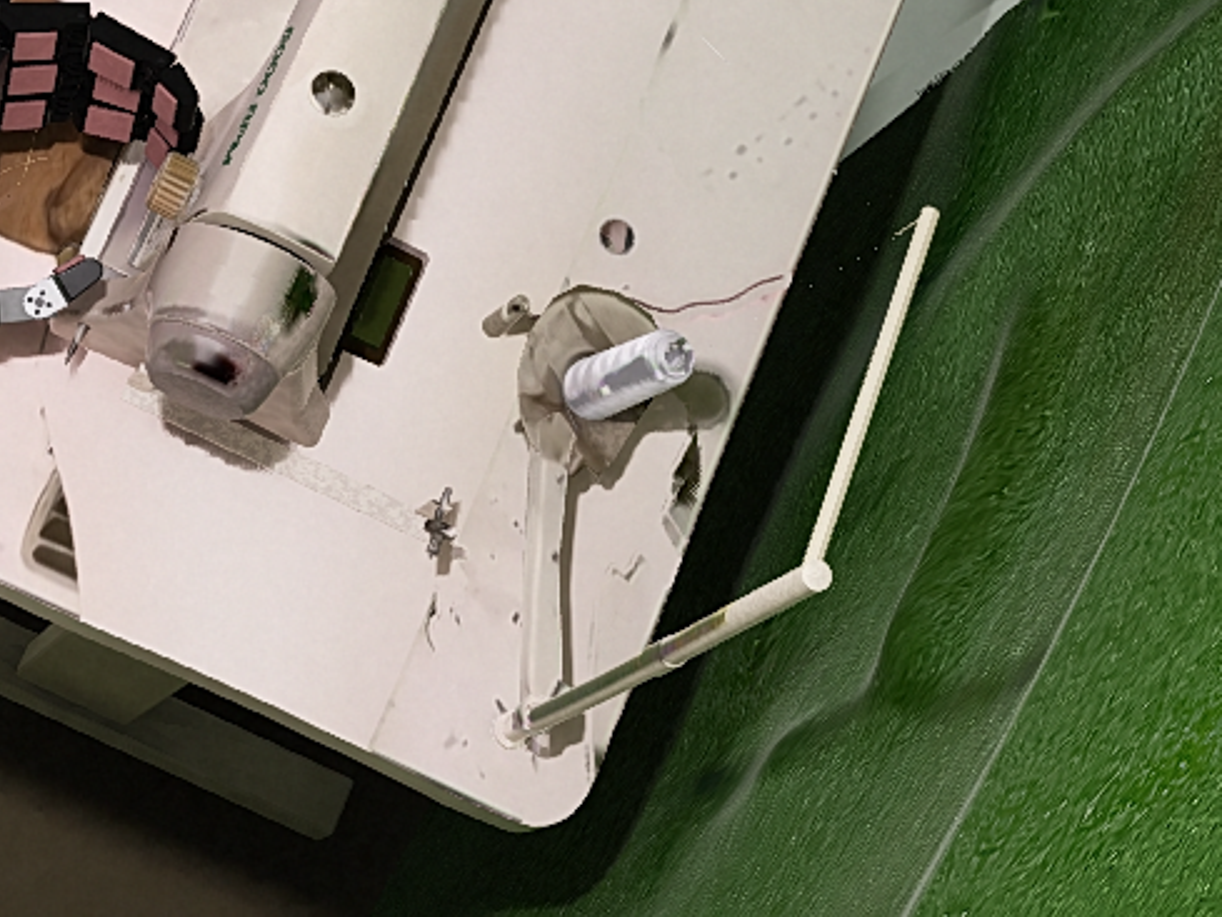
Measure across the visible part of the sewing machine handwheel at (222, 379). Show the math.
Physical span ≈ 7.8 cm
Opposite edges: (147, 342), (264, 400)
Span in pixels = sqrt((264 - 147)^2 + (400 - 342)^2) = 131 px
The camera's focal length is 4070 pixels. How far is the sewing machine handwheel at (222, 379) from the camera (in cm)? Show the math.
Distance from the camera = focal length * physical span / span in pixels = 4070 * 7.8 / 131 = 242.3 cm
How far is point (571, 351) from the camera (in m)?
2.638
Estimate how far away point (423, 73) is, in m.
2.702
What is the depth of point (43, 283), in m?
2.477
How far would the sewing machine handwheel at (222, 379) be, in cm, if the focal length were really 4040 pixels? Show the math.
Distance from the camera = focal length * physical span / span in pixels = 4040 * 7.8 / 131 = 240.5 cm
